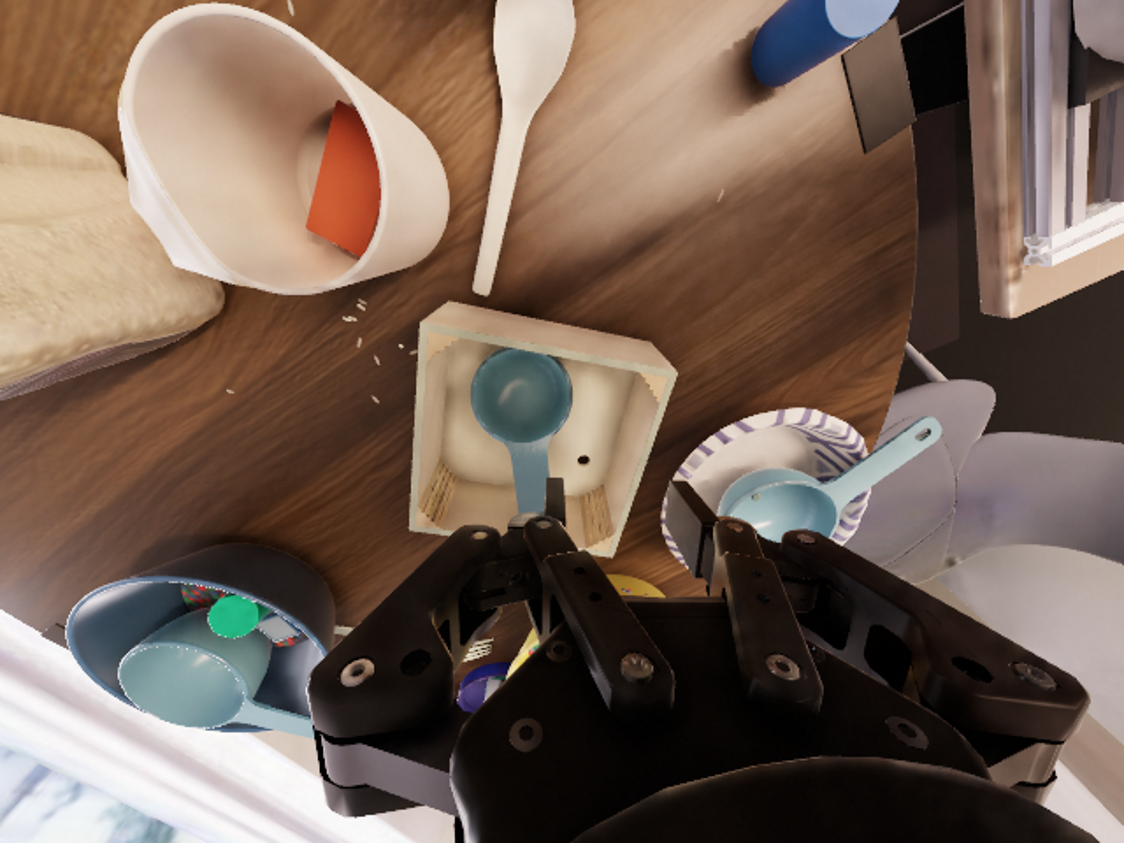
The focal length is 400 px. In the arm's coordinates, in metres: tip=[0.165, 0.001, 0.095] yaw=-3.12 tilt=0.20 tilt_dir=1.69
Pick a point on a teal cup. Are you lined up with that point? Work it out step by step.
Teal cup: pixel (190, 675)
Spot straight below the gripper: (588, 394)
Offset right in the picture ≈ -0.319 m
Offset up in the picture ≈ -0.245 m
Picture right, in the arm's axes = (cos(yaw), sin(yaw)) = (cos(-3.12), sin(-3.12)) = (-1.000, -0.022)
Picture up, in the arm's axes = (-sin(yaw), cos(yaw)) = (0.022, -1.000)
Move = offset right × picture right + offset up × picture up = -0.319 × (-1.000, -0.022) + (-0.245) × (0.022, -1.000) = (0.314, 0.252) m
Goal = tip + move = (0.165, 0.001) + (0.314, 0.252) = (0.479, 0.253) m
Length of the move = √(0.314² + 0.252²) = 0.403 m
Lined up (within 0.02 m)? 0.403 ≥ 0.02, so no
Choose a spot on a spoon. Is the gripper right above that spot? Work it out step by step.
Spoon: pixel (527, 58)
Spot straight below the gripper: (588, 394)
Offset right in the picture ≈ -0.041 m
Offset up in the picture ≈ 0.176 m
Picture right, in the arm's axes = (cos(yaw), sin(yaw)) = (cos(-3.12), sin(-3.12)) = (-1.000, -0.022)
Picture up, in the arm's axes = (-sin(yaw), cos(yaw)) = (0.022, -1.000)
Move = offset right × picture right + offset up × picture up = -0.041 × (-1.000, -0.022) + 0.176 × (0.022, -1.000) = (0.045, -0.175) m
Goal = tip + move = (0.165, 0.001) + (0.045, -0.175) = (0.210, -0.174) m
Length of the move = √(0.045² + (-0.175)²) = 0.181 m
Lined up (within 0.02 m)? 0.181 ≥ 0.02, so no
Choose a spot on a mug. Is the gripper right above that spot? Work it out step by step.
Mug: pixel (239, 83)
Spot straight below the gripper: (588, 394)
Offset right in the picture ≈ -0.145 m
Offset up in the picture ≈ 0.145 m
Picture right, in the arm's axes = (cos(yaw), sin(yaw)) = (cos(-3.12), sin(-3.12)) = (-1.000, -0.022)
Picture up, in the arm's axes = (-sin(yaw), cos(yaw)) = (0.022, -1.000)
Move = offset right × picture right + offset up × picture up = -0.145 × (-1.000, -0.022) + 0.145 × (0.022, -1.000) = (0.148, -0.142) m
Goal = tip + move = (0.165, 0.001) + (0.148, -0.142) = (0.313, -0.141) m
Length of the move = √(0.148² + (-0.142)²) = 0.205 m
Lined up (within 0.02 m)? 0.205 ≥ 0.02, so no
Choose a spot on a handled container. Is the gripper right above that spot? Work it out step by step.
Handled container: pixel (806, 510)
Spot straight below the gripper: (588, 394)
Offset right in the picture ≈ 0.173 m
Offset up in the picture ≈ -0.086 m
Picture right, in the arm's axes = (cos(yaw), sin(yaw)) = (cos(-3.12), sin(-3.12)) = (-1.000, -0.022)
Picture up, in the arm's axes = (-sin(yaw), cos(yaw)) = (0.022, -1.000)
Move = offset right × picture right + offset up × picture up = 0.173 × (-1.000, -0.022) + (-0.086) × (0.022, -1.000) = (-0.175, 0.082) m
Goal = tip + move = (0.165, 0.001) + (-0.175, 0.082) = (-0.010, 0.083) m
Length of the move = √((-0.175)² + 0.082²) = 0.193 m
Lined up (within 0.02 m)? 0.193 ≥ 0.02, so no
